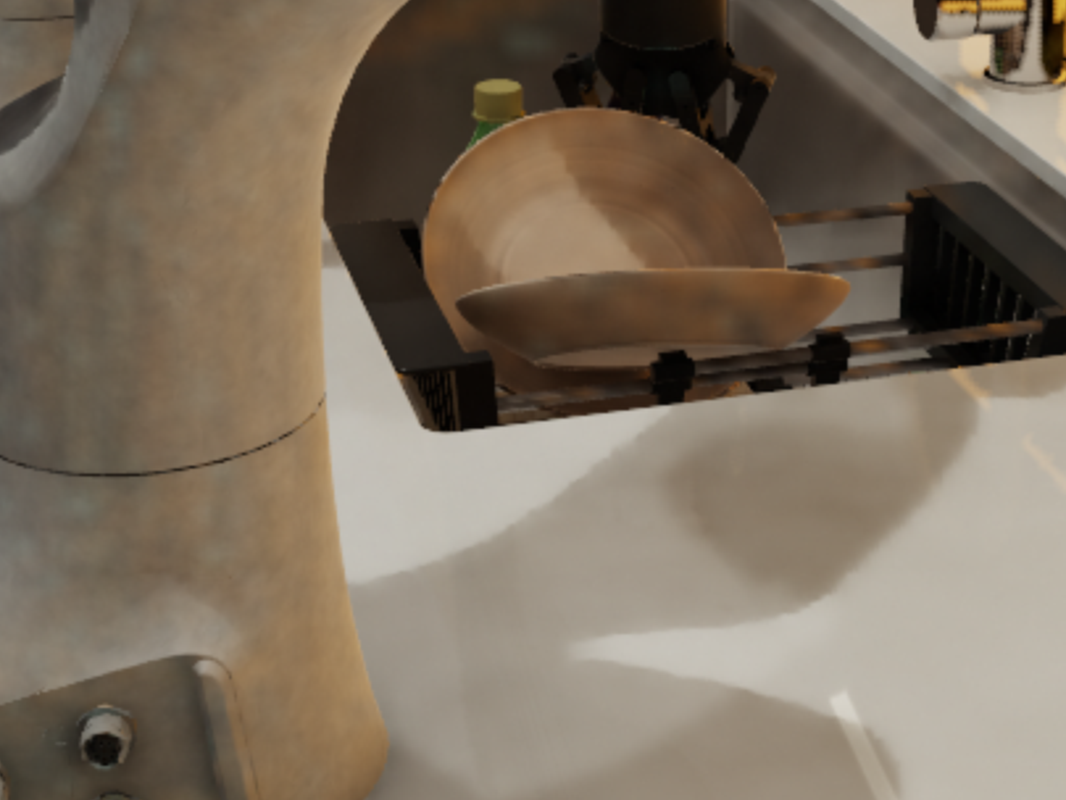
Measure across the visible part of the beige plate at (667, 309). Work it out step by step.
Physical span ≈ 17.7 cm
Edges: (466, 319), (825, 319)
Apparent span = 825 - 466 = 359 px
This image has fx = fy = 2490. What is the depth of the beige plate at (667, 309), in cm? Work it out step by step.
Depth = focal length × physical span / apparent span = 2490 × 17.7 / 359 = 122.8 cm
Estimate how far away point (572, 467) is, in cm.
102.7
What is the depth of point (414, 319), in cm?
122.4
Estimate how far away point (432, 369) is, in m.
1.17
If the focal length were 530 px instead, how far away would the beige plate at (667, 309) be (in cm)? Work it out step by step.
Depth = focal length × physical span / apparent span = 530 × 17.7 / 359 = 26.1 cm
